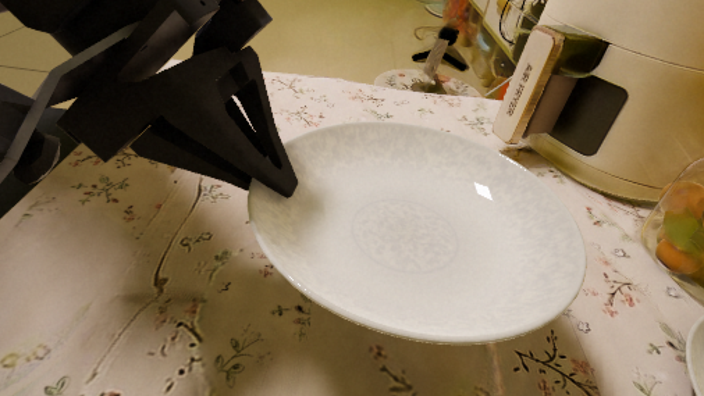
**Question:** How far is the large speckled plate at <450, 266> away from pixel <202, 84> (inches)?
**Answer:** ~5.8 inches.

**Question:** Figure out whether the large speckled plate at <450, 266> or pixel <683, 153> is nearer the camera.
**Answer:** The large speckled plate at <450, 266>.

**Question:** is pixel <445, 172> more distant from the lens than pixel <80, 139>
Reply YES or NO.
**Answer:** YES.

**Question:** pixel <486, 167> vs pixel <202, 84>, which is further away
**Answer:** Pixel <486, 167>.

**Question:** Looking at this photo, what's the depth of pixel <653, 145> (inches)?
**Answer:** ~14.6 inches.

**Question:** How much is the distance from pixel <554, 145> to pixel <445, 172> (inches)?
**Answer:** ~8.8 inches.

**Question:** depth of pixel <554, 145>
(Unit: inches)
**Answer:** ~17.1 inches.

